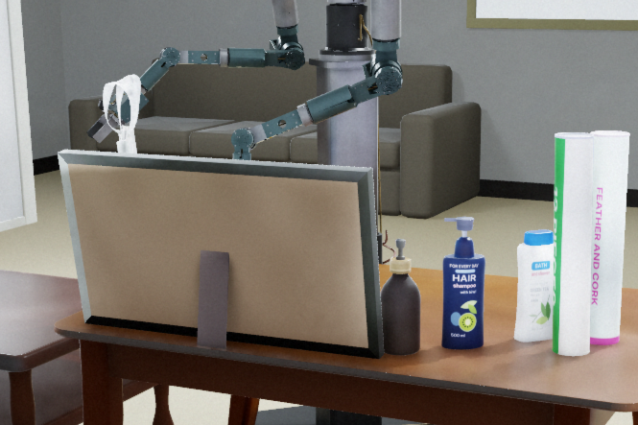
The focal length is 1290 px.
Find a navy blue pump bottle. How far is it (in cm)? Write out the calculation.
Pixel: (466, 311)
Edges: (462, 349), (464, 216)
Apparent size = sqrt((464 - 462)^2 + (349 - 216)^2) = 133 px
Actual size: about 24.6 cm
Distance from the camera = focal length * actual size / apparent size = 1290 * 24.6 / 133 = 238.6 cm
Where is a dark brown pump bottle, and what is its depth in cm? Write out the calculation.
Pixel: (405, 314)
Edges: (401, 239), (401, 355)
Apparent size = 355 - 239 = 116 px
Actual size: about 21.2 cm
Distance from the camera = focal length * actual size / apparent size = 1290 * 21.2 / 116 = 235.8 cm
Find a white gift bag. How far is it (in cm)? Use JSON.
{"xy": [133, 96], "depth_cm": 261.9}
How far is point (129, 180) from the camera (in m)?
2.39
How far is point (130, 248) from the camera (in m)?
2.45
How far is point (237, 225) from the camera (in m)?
2.33
